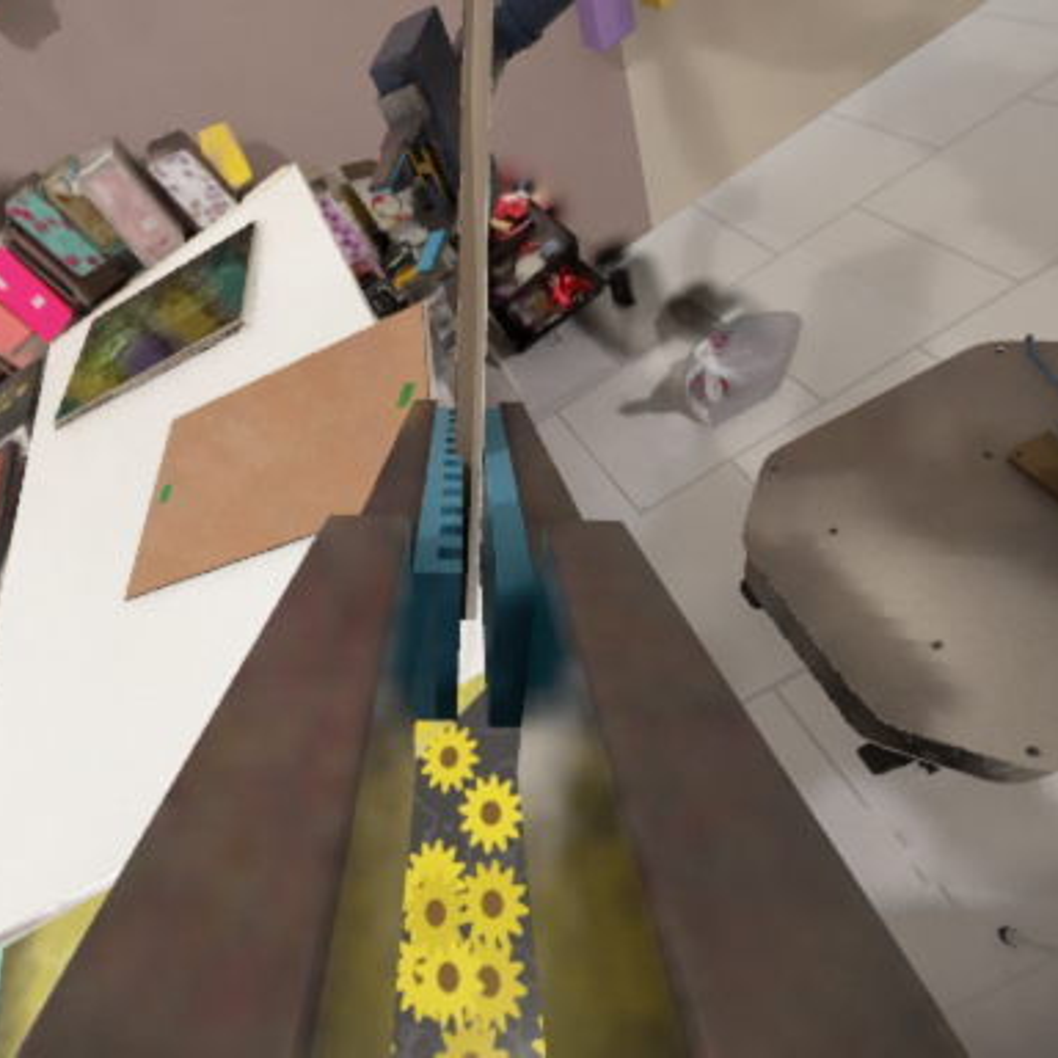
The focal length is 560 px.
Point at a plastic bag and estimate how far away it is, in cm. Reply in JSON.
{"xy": [742, 367], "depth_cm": 129.4}
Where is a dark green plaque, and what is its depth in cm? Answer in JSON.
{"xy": [139, 340], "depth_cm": 68.1}
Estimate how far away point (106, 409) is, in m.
0.656
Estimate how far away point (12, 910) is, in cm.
35.9
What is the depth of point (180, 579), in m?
0.440
